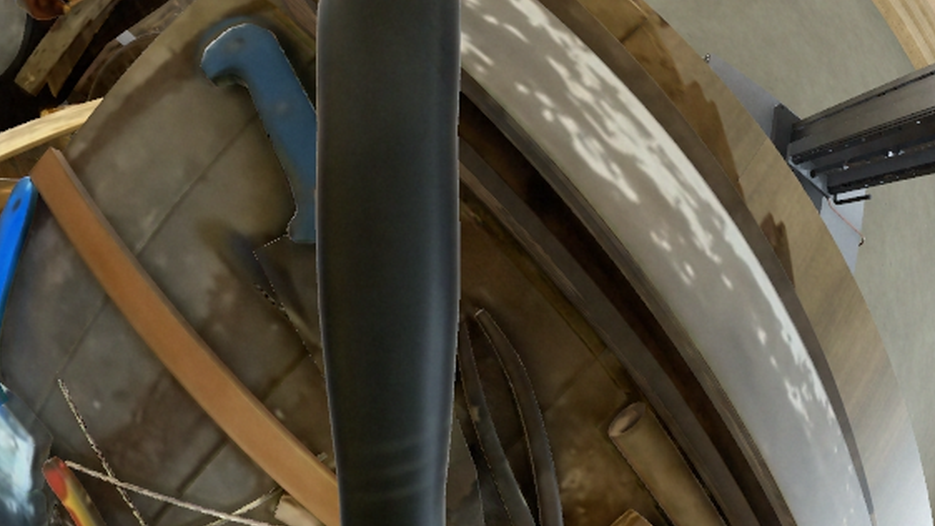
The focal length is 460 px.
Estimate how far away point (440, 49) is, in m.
0.08
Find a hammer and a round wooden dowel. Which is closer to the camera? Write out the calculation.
Hammer: at (400, 315), depth ≈ 9.0 cm
Round wooden dowel: at (644, 448), depth ≈ 17.9 cm
Compare the depths: 9.0 < 17.9
Closer: hammer
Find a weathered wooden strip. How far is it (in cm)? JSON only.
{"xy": [558, 99], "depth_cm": 12.6}
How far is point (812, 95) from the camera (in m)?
1.04
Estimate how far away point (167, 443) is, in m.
0.20
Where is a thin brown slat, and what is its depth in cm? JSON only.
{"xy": [212, 385], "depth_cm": 18.4}
